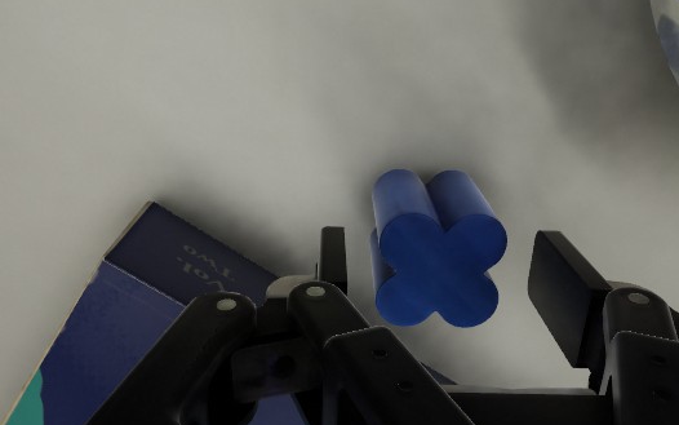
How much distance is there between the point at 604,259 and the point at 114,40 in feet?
0.601

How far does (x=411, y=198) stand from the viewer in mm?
165

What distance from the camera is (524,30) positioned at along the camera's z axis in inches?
6.88

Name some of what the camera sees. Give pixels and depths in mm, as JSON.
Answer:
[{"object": "blue block", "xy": [418, 237], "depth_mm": 156}]

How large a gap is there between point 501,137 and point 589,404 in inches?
4.34

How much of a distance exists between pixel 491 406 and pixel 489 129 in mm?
114

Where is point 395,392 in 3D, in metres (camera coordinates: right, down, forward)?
(0.008, 0.027, 0.084)

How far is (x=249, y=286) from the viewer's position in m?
0.189

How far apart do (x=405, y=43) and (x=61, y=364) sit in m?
0.145

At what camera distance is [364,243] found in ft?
0.663

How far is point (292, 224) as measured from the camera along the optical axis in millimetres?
199

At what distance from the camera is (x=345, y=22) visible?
0.174m

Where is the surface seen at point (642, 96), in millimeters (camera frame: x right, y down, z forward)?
(98, -37, 182)

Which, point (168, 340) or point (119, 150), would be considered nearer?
point (168, 340)

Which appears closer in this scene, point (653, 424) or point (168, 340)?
point (653, 424)

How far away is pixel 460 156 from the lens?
0.190 m

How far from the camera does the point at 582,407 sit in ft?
0.305
